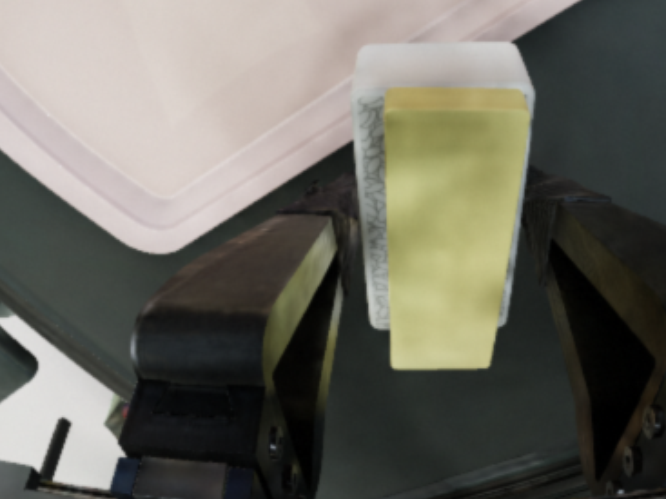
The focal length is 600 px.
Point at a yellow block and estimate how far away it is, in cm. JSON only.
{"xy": [463, 151], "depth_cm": 10.9}
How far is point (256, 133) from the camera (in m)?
0.181
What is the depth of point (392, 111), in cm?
10.4
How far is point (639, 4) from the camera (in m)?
0.155
